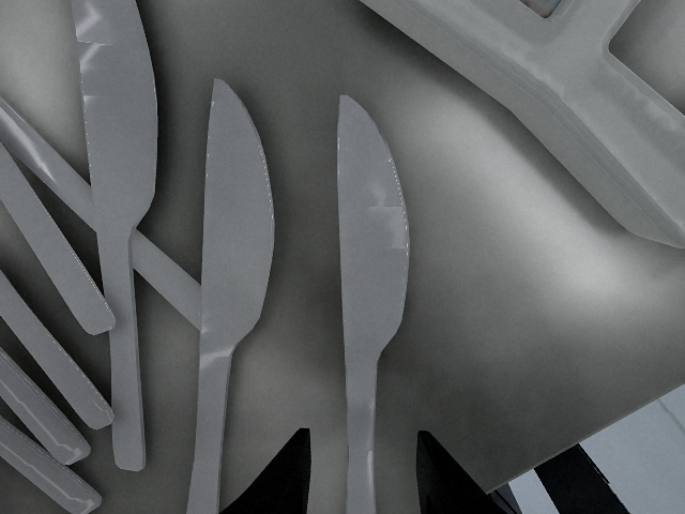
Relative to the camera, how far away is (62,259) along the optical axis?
9.7cm

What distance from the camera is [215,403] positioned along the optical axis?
0.112m

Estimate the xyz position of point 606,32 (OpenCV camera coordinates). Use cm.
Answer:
(5.1, -4.3, 6.7)

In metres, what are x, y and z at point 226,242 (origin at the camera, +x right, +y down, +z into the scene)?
(-0.032, -0.004, 0.096)

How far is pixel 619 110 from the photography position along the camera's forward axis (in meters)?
0.071

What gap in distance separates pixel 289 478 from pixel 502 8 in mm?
102

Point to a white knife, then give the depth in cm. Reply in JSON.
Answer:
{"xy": [367, 323], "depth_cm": 10.4}

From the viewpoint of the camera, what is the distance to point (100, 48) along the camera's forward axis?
8.3 centimetres

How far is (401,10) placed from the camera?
0.072m

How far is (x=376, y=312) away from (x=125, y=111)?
0.277 feet

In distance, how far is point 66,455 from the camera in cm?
11.9

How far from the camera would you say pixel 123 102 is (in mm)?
86

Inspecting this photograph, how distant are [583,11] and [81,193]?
12.4 centimetres

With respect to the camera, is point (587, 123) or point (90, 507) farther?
point (90, 507)

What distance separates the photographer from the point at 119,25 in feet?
0.266

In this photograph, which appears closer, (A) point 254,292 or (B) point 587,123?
(B) point 587,123

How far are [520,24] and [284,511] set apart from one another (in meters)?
0.105

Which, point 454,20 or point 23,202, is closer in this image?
point 454,20
